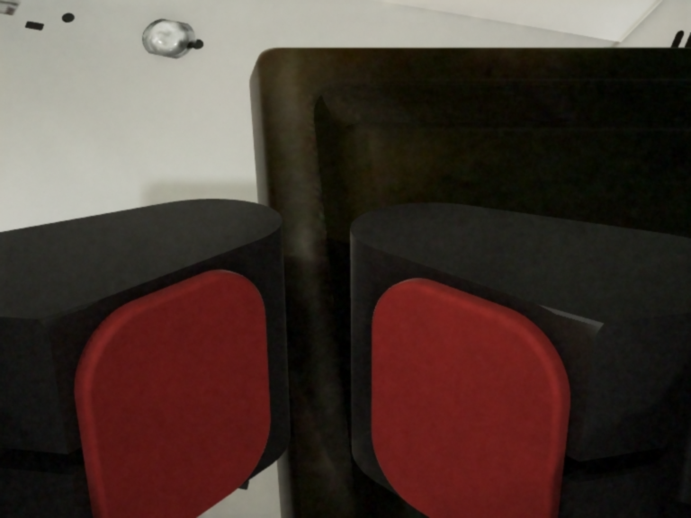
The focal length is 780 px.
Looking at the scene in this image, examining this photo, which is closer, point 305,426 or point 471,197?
point 305,426

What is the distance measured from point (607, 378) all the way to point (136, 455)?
0.187ft

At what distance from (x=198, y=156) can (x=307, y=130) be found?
0.425 ft

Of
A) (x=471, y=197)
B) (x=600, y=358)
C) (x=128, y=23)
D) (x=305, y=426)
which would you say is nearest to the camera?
(x=600, y=358)

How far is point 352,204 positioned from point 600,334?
0.081 meters

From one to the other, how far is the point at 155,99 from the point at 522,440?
0.734 ft

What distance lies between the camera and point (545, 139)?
166 mm

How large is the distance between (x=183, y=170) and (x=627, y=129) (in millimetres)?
157

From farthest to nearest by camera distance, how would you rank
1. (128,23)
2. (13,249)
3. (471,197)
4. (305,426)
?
(128,23)
(471,197)
(305,426)
(13,249)

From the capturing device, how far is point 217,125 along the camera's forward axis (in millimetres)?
279

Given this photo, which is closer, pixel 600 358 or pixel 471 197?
pixel 600 358

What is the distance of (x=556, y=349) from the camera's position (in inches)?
3.44

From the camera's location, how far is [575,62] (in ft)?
0.530

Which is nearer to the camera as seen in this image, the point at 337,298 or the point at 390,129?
the point at 337,298

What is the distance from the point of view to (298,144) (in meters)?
0.151

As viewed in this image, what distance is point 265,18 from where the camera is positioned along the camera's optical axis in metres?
0.297

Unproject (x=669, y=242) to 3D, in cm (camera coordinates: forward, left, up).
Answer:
(10.7, -4.4, 0.2)

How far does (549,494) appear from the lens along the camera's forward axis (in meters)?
0.091

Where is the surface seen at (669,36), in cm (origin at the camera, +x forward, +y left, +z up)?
(28.8, -12.0, 8.2)

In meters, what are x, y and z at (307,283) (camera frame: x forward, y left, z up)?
(0.140, 0.007, -0.004)

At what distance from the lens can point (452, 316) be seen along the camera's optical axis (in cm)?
9.5

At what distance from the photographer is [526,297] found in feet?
0.294

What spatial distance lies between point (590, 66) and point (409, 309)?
0.088 m
